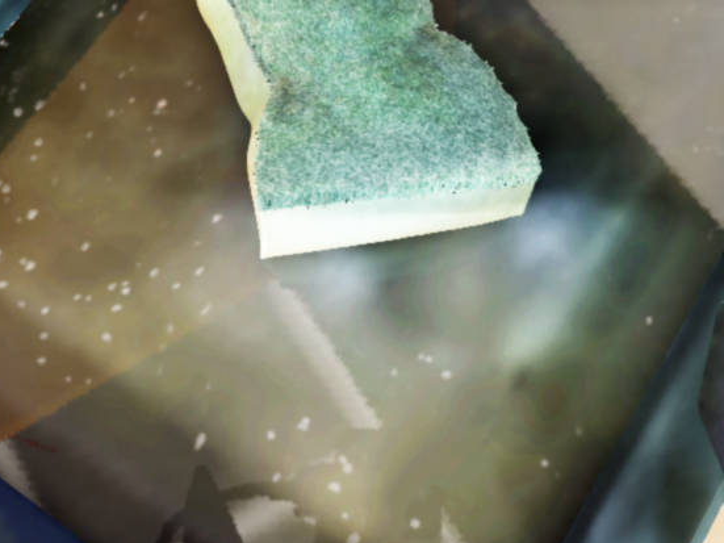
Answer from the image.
Estimate the sideways and vertical offset of the green sponge seen at (x=390, y=159) from the gripper's line of sight.
Answer:
right: 1.3 centimeters / up: 1.0 centimeters
TCP to pixel (x=603, y=418), side/vertical/depth components?
Answer:
right: 5.6 centimeters / down: 3.8 centimeters / forward: 5.6 centimeters
would 3 centimeters of forward travel leave the gripper short of the green sponge seen at (x=390, y=159)
Answer:
yes
lateral offset of pixel (x=394, y=166) from the gripper fingers?
Answer:
right: 1.4 centimeters
Compute the distance from the fingertips to pixel (x=379, y=234).
Answer:
8.0 centimeters
fingertips to pixel (x=394, y=166), forward component along the gripper's axis only?
Answer:
6.5 centimeters
